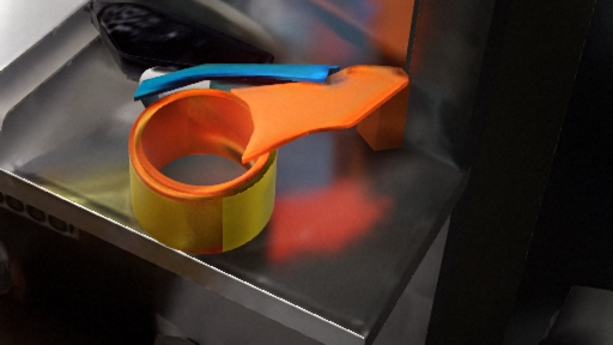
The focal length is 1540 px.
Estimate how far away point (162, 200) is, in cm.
90.0
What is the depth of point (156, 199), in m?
0.903
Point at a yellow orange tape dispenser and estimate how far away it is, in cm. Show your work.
Position in the image: (190, 218)
Edge pixels: (269, 64), (269, 220)
Span in pixels = 220 - 64 = 156 px
Real span ~ 9.5 cm
Depth = focal length * real span / span in pixels = 1540 * 9.5 / 156 = 93.8 cm
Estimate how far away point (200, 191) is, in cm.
89.1
